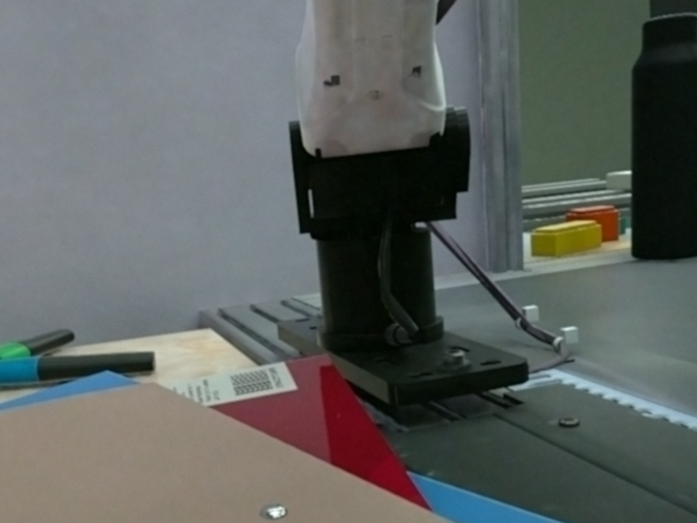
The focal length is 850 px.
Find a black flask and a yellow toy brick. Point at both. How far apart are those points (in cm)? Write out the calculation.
Black flask: at (675, 46), depth ≈ 75.3 cm
Yellow toy brick: at (560, 243), depth ≈ 88.6 cm
Gap across the image ≈ 16.4 cm
Depth gap = 88.6 − 75.3 = 13.3 cm
Total distance = √(gap across the image² + depth gap²) = √(16.4² + 13.3²) = 21.1 cm
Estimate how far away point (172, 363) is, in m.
0.58
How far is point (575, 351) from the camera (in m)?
0.49
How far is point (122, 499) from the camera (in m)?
0.22
